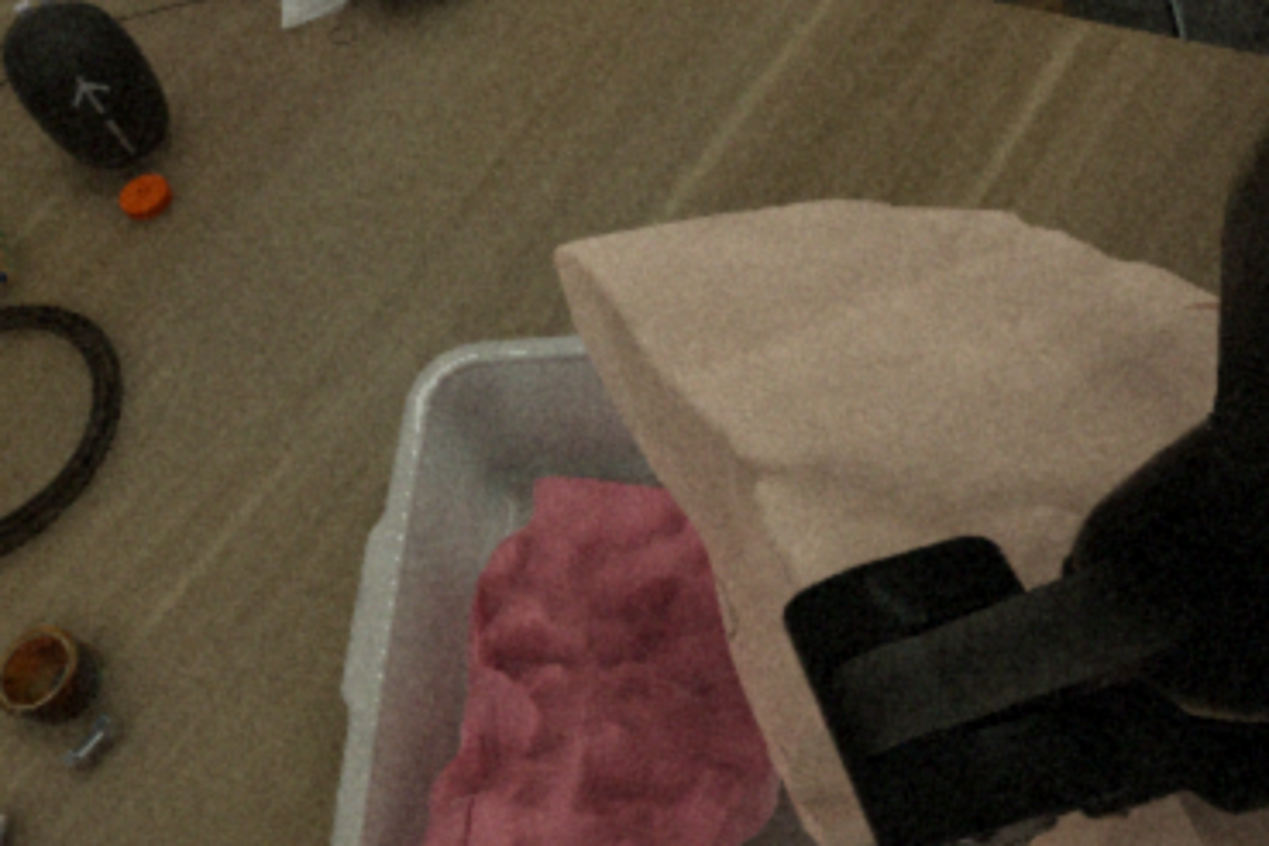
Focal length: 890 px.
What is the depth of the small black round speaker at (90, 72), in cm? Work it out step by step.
Actual size: about 9.3 cm
Edge pixels: (48, 133), (122, 27)
Apparent size = sqrt((122 - 48)^2 + (133 - 27)^2) = 129 px
Depth = focal length * actual size / apparent size = 890 * 9.3 / 129 = 64.2 cm
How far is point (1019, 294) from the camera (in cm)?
17.4
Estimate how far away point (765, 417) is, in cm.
15.1
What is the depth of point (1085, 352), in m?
0.162
